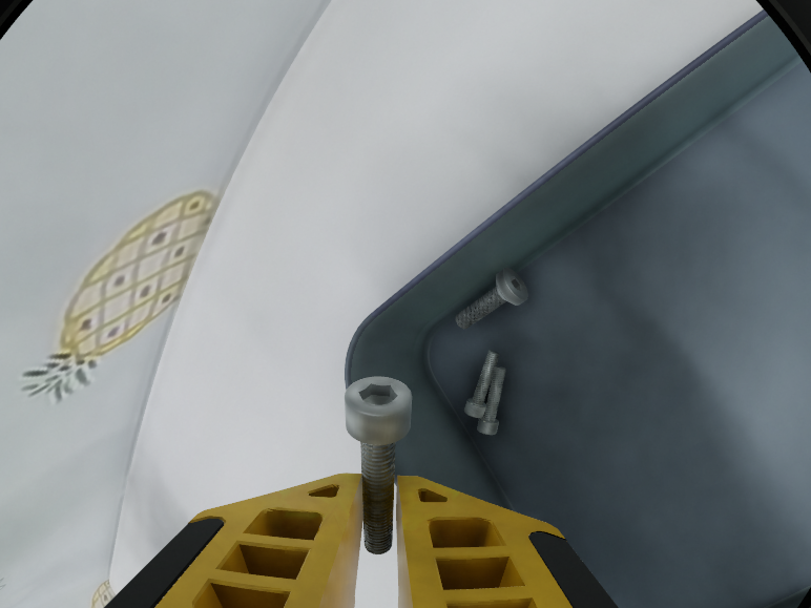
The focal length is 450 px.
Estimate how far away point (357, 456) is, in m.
0.203
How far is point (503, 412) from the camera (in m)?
0.160
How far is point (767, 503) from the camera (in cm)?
10.9
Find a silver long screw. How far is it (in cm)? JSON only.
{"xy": [379, 432], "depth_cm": 7.9}
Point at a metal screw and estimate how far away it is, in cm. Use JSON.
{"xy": [486, 305], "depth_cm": 14.9}
